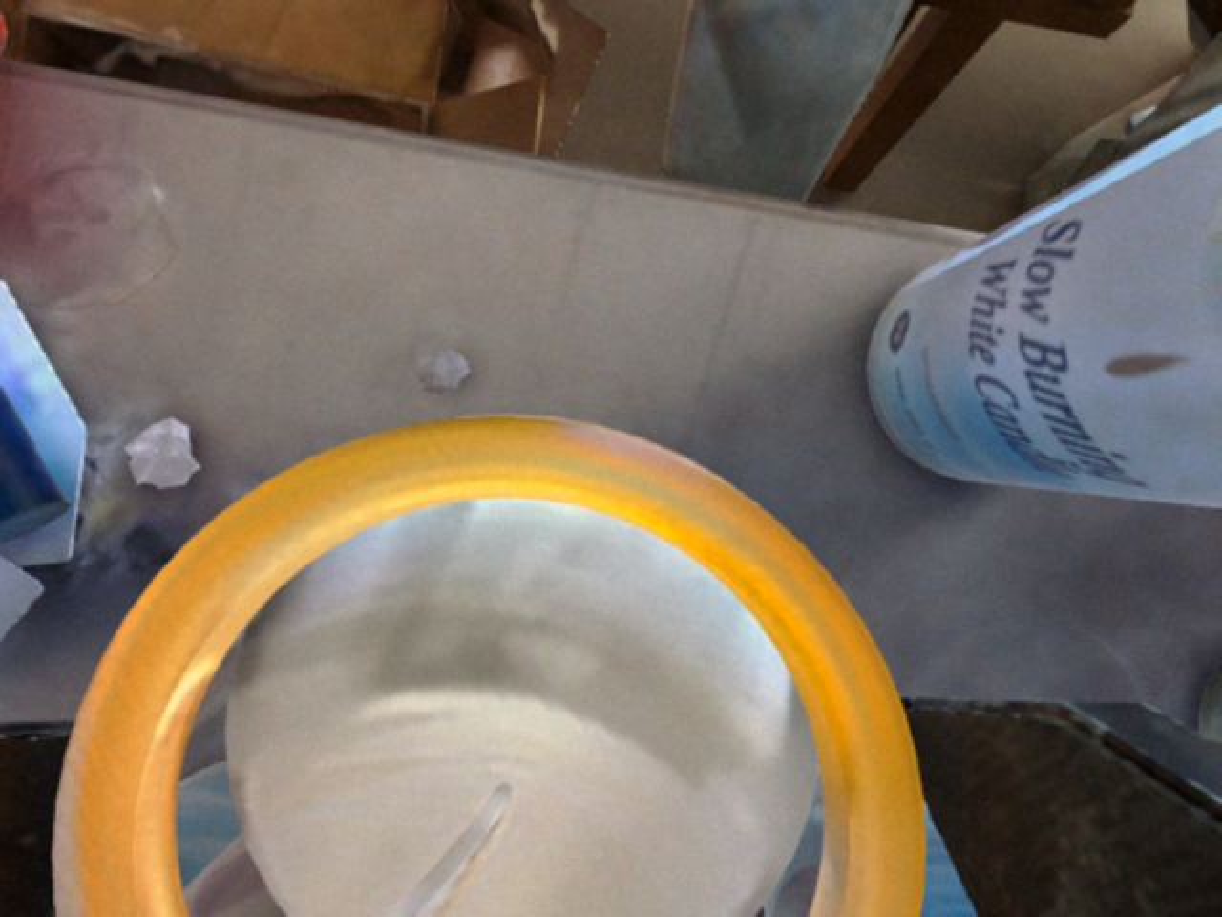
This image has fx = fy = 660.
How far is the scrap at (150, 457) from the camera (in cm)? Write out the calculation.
Actual span ~ 1.8 cm
Opposite edges: (129, 464), (190, 446)
Apparent span = sqrt((190 - 129)**2 + (464 - 446)**2) = 64 px
Depth = focal length * actual span / apparent span = 660 * 1.8 / 64 = 18.6 cm
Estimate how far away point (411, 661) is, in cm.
7.7
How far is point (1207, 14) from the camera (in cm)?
30.5
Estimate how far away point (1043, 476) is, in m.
0.141
